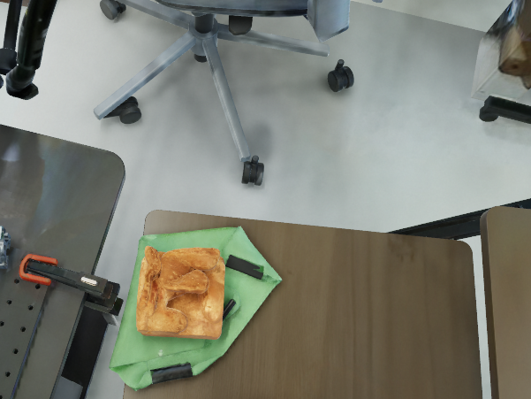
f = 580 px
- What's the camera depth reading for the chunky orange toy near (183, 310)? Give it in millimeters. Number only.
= 702
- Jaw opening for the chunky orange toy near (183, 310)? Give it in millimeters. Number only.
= 102
